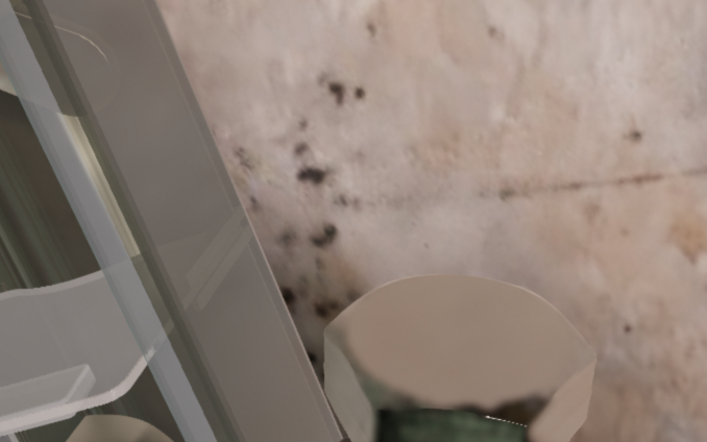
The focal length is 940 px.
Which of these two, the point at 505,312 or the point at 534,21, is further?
the point at 534,21

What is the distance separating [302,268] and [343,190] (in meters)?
0.017

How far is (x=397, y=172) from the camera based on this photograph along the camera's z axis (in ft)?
0.518

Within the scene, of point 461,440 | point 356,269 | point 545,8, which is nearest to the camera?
point 461,440

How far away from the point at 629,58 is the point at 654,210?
0.026 meters

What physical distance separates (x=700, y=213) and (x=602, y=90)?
26 millimetres

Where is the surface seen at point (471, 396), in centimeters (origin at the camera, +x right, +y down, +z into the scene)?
(1.1, 1.6, 8.4)

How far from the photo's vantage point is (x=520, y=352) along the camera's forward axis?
90 mm

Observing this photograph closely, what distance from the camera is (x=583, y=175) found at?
0.503 ft

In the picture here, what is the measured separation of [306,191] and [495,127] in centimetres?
3.4

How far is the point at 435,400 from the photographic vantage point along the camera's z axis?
8.3cm

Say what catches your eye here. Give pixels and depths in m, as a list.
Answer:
- screw [502, 351]: 0.090 m

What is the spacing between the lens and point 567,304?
0.162m

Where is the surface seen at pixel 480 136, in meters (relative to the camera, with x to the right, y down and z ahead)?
(0.021, -0.014, 0.153)

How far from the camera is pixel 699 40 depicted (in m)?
0.143

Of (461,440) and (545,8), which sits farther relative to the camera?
(545,8)

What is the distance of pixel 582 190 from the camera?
0.154 metres

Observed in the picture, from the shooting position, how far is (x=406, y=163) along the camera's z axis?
15.7cm
